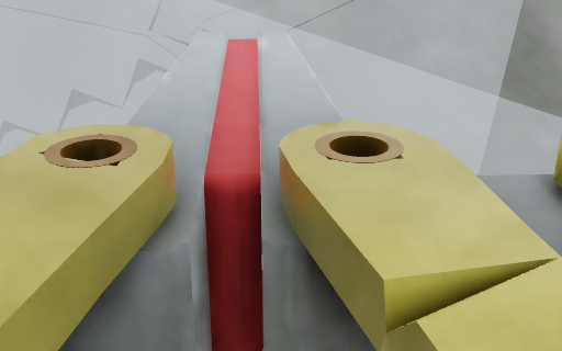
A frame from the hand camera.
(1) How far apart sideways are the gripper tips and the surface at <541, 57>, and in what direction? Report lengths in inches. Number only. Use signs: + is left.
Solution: -2.5
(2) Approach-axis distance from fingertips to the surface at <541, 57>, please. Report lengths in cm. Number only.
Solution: 3.4
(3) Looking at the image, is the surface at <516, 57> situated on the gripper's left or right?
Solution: right
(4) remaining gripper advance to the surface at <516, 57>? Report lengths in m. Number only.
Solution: 0.034
